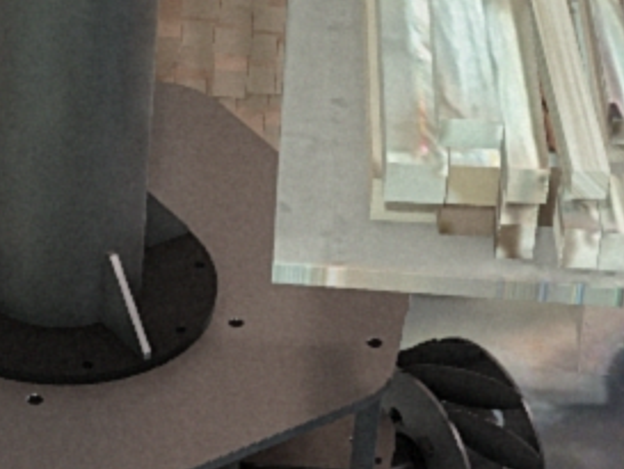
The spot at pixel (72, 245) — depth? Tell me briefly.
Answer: Depth: 11 feet.
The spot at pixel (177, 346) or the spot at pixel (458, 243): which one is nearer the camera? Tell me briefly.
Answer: The spot at pixel (458, 243) is closer to the camera.
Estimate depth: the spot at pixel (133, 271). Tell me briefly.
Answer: About 11 feet.
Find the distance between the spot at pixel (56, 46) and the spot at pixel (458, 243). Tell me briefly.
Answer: roughly 2 feet
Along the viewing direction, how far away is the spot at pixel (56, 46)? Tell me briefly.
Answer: About 10 feet from the camera.
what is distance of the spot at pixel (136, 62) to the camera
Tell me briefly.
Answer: It's about 11 feet away.
